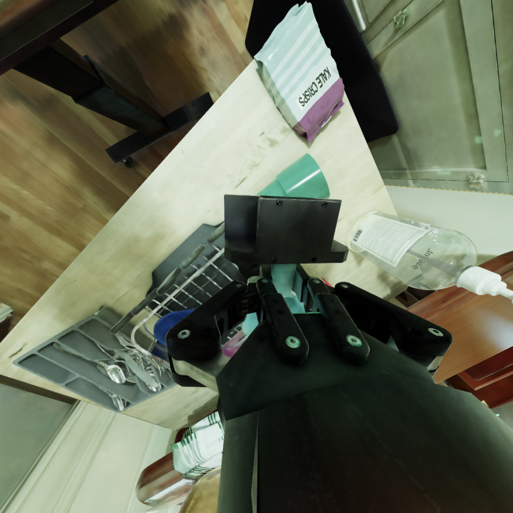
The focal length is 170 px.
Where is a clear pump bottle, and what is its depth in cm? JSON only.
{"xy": [440, 260], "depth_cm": 23.6}
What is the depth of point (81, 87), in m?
0.432
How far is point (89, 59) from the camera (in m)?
0.429
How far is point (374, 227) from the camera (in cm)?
34.5
